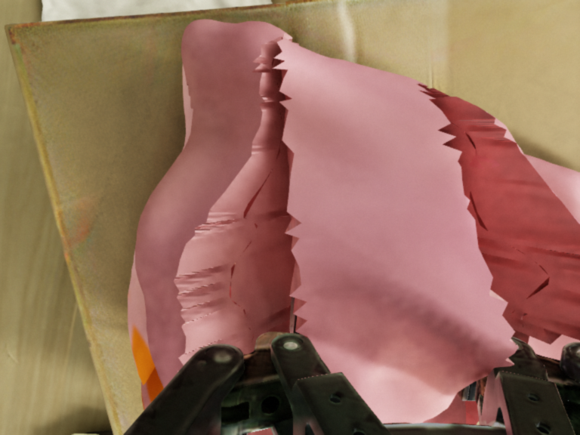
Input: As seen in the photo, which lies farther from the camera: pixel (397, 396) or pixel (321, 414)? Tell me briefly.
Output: Pixel (397, 396) sits farther back.
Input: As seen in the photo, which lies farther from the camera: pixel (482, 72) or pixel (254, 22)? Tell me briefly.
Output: Pixel (482, 72) sits farther back.
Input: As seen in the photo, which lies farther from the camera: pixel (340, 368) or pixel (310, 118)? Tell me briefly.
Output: Pixel (310, 118) sits farther back.
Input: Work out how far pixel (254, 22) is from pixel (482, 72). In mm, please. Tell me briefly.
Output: That's roughly 119 mm.
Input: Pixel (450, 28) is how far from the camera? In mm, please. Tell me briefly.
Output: Around 207 mm.
